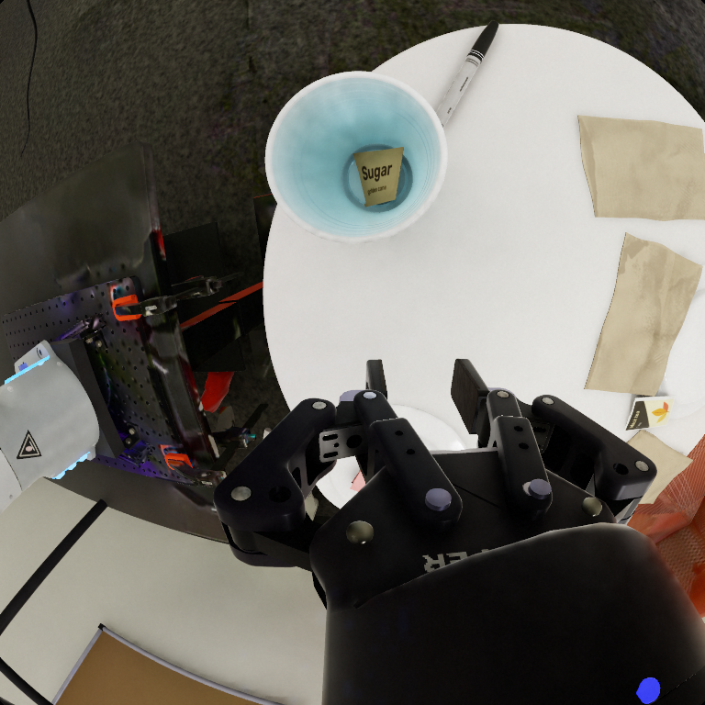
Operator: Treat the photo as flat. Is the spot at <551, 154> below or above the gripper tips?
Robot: In the photo, the spot at <551, 154> is above the gripper tips.
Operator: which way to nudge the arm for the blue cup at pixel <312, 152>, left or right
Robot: Left, judging by the image.
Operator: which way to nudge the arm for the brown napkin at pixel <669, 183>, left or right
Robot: Right, judging by the image.
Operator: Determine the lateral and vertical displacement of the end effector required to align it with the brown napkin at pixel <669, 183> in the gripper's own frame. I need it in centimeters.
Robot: Move the gripper 26.9 cm right and 15.1 cm up.
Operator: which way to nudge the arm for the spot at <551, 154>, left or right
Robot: Right, judging by the image.
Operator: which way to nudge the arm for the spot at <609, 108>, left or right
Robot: Right, judging by the image.
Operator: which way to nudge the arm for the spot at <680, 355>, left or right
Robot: Right, judging by the image.
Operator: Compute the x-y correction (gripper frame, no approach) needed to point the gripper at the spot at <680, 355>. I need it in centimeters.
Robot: To line the gripper up with the spot at <680, 355> in its own frame, it should move 31.6 cm right and 2.0 cm down.
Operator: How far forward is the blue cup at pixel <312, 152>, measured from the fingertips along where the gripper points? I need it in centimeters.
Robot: 8.1 cm from the fingertips.
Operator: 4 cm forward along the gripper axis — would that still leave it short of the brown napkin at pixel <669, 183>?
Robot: Yes.
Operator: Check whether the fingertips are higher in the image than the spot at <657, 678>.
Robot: Yes.
